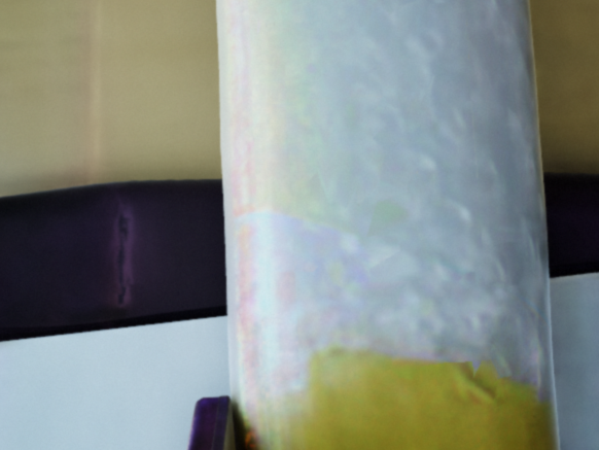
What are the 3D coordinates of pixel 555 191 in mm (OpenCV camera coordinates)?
(71, -9, 213)

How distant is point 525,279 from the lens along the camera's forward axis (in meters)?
0.147

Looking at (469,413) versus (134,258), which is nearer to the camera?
(469,413)

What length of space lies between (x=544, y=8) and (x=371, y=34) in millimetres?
118

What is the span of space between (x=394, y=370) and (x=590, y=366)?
84 millimetres

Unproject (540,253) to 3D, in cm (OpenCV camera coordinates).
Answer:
(4.8, 0.6, 15.1)

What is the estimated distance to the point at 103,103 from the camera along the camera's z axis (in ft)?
0.764

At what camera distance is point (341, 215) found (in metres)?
0.144

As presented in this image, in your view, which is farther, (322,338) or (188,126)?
(188,126)

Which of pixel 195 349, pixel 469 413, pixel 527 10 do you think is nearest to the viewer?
pixel 469 413

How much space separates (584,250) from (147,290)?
0.387 ft

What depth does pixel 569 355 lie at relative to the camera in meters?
0.200

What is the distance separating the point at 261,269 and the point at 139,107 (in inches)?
4.25

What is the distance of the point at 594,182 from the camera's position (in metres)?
0.215

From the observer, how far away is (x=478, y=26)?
0.154 metres

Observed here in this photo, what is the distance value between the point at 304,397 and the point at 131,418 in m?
0.072

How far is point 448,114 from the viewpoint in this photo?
0.150 m

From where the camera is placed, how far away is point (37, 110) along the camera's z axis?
0.231 meters

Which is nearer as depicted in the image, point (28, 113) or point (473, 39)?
point (473, 39)

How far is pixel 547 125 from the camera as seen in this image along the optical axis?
23.8 cm

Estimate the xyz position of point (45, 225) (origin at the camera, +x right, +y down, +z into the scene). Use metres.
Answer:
(-0.068, 0.000, 0.201)

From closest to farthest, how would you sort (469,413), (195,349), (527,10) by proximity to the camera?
1. (469,413)
2. (527,10)
3. (195,349)

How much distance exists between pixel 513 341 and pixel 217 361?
0.269ft
